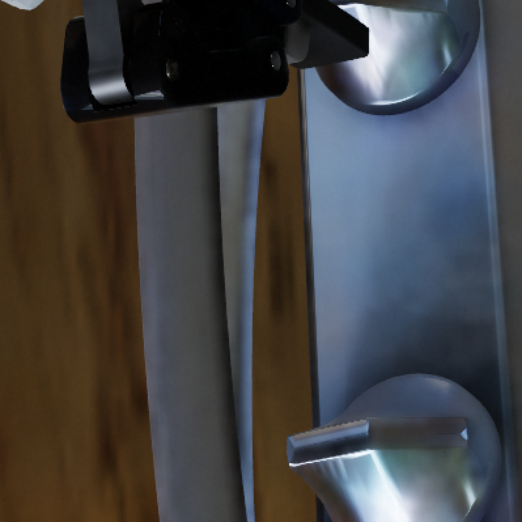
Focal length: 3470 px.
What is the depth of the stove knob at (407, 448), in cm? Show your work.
True size ≈ 5.3 cm
Edges: (286, 448), (501, 448)
Size in pixels = 501 - 286 = 215 px
Distance from the camera = focal length * true size / size in pixels = 3470 * 5.3 / 215 = 85.5 cm
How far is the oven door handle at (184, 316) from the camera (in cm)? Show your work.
True size ≈ 2.3 cm
Edges: (142, 320), (226, 314)
Size in pixels = sqrt((226 - 142)^2 + (320 - 314)^2) = 84 px
Distance from the camera = focal length * true size / size in pixels = 3470 * 2.3 / 84 = 95.0 cm
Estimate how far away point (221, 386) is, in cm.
95.3
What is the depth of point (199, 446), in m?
0.944
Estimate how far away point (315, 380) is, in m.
0.887
